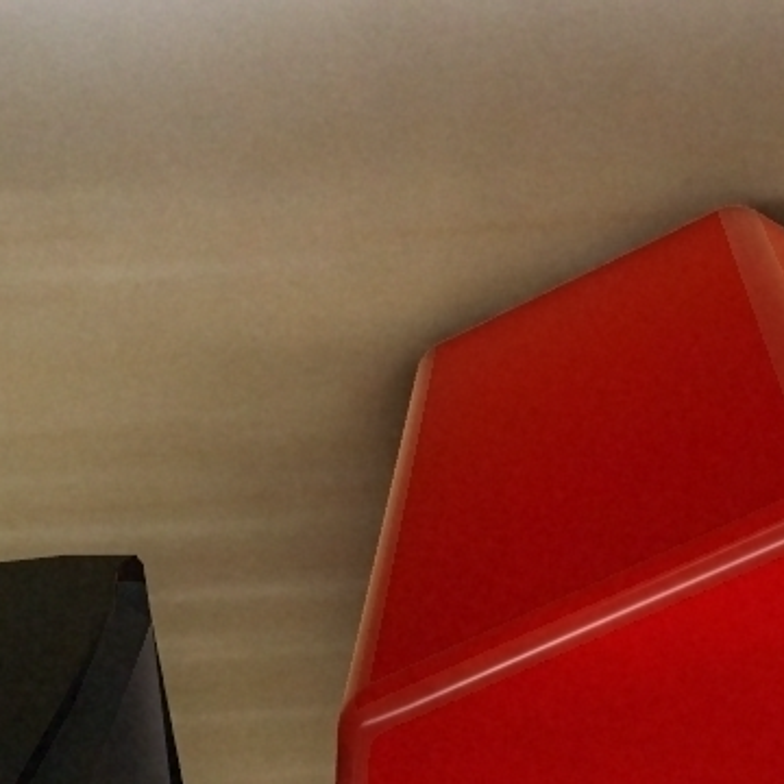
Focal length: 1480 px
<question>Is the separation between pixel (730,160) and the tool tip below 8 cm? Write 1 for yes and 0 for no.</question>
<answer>1</answer>
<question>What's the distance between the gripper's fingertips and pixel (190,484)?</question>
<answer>Close to 4.1 cm.</answer>
